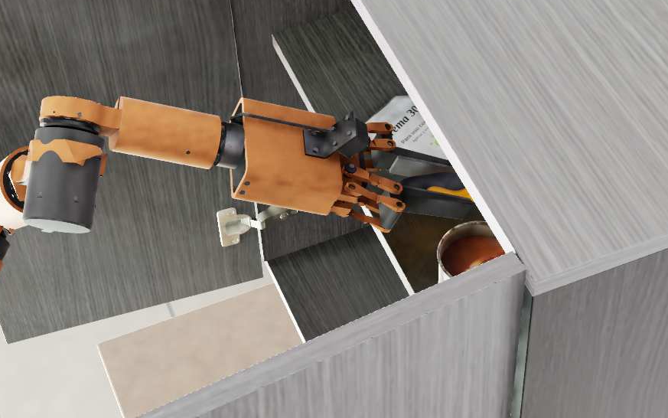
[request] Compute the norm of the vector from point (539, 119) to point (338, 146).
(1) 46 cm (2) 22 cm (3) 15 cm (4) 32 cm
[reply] (4) 32 cm
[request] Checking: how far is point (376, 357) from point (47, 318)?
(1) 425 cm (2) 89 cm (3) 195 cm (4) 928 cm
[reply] (2) 89 cm
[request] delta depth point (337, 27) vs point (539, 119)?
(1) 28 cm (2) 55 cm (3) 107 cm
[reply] (2) 55 cm
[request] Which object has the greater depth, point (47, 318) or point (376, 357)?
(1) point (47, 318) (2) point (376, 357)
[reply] (1) point (47, 318)
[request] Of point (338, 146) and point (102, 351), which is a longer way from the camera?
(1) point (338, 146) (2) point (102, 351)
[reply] (2) point (102, 351)
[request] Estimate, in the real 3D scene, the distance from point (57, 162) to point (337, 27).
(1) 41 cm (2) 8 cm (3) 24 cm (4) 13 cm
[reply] (1) 41 cm
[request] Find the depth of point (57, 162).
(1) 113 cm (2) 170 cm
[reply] (1) 113 cm
